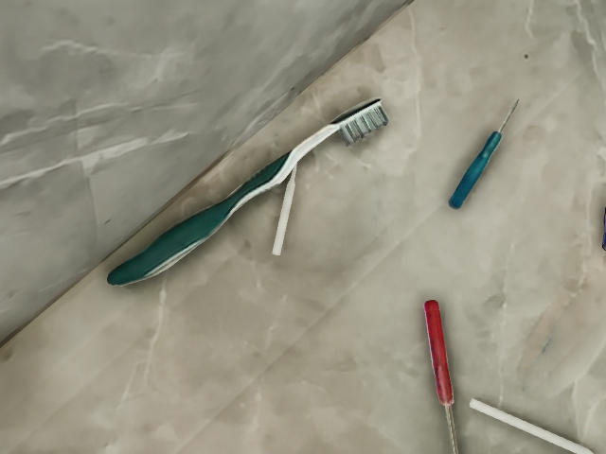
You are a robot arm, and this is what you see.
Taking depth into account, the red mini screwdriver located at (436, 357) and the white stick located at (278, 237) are 4.2 in apart.
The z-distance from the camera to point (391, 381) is 13.2 in.
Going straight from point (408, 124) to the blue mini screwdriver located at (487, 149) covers 1.9 in.
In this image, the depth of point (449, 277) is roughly 13.8 in.
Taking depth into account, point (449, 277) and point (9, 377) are 9.6 in apart.
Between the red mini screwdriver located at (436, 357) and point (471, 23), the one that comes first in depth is the red mini screwdriver located at (436, 357).
